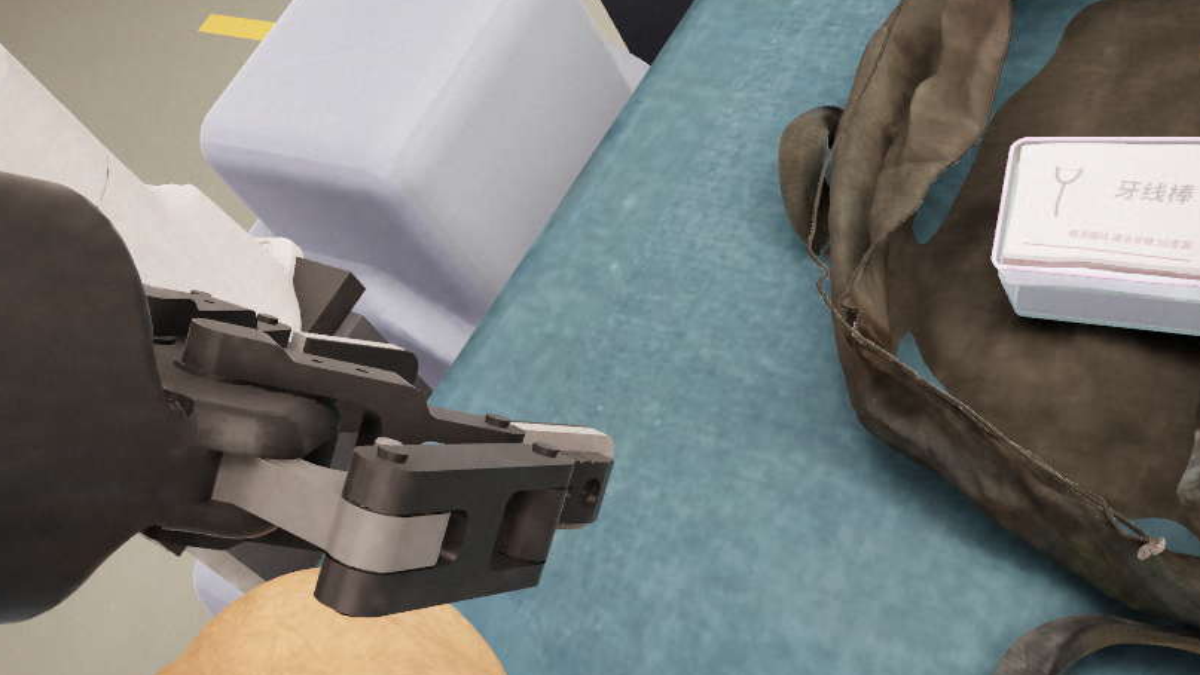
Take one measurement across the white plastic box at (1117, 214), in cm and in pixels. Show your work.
Actual size ≈ 7.0 cm
Opposite edges: (1105, 325), (1126, 137)
Apparent size = √((1126 - 1105)² + (325 - 137)²) = 189 px
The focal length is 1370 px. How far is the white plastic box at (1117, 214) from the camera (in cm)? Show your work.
Depth = focal length · actual size / apparent size = 1370 · 7.0 / 189 = 50.7 cm
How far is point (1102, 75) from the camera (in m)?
0.592
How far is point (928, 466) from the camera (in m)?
0.492
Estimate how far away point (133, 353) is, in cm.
20.9
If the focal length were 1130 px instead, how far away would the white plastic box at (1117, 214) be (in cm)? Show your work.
Depth = focal length · actual size / apparent size = 1130 · 7.0 / 189 = 41.9 cm
